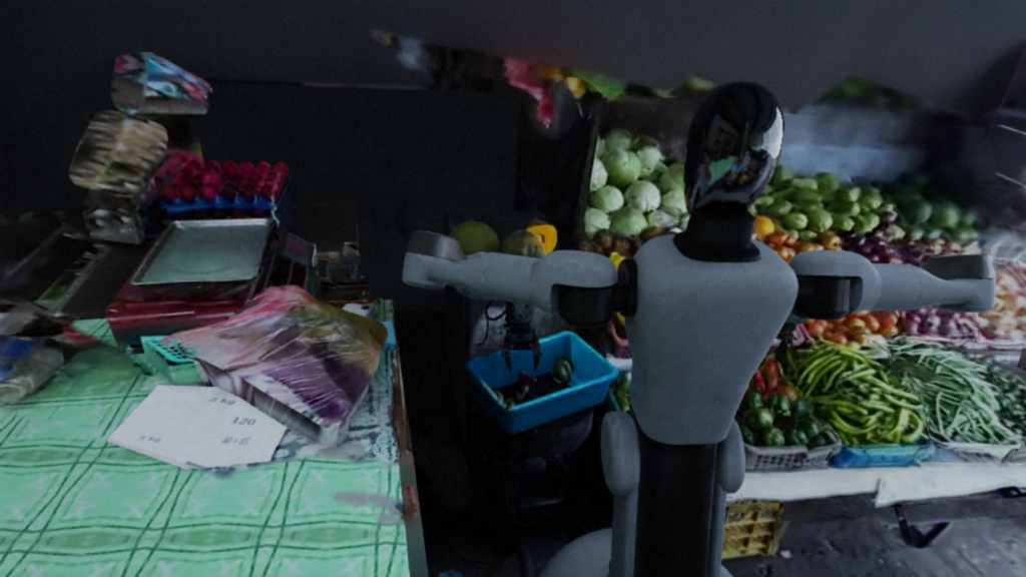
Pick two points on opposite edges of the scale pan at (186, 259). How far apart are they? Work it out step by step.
Actual size ≈ 24.4 cm
Edge pixels: (144, 259), (264, 257)
Size in pixels = √((264 - 144)² + (259 - 257)²) = 120 px
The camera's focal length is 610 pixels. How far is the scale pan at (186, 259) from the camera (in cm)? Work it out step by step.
Distance = focal length × actual size / size in pixels = 610 × 24.4 / 120 = 124.0 cm
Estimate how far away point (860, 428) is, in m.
1.668
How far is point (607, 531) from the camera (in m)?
1.592
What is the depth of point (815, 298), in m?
1.070
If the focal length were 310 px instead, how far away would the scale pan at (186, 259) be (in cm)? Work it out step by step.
Distance = focal length × actual size / size in pixels = 310 × 24.4 / 120 = 63.0 cm
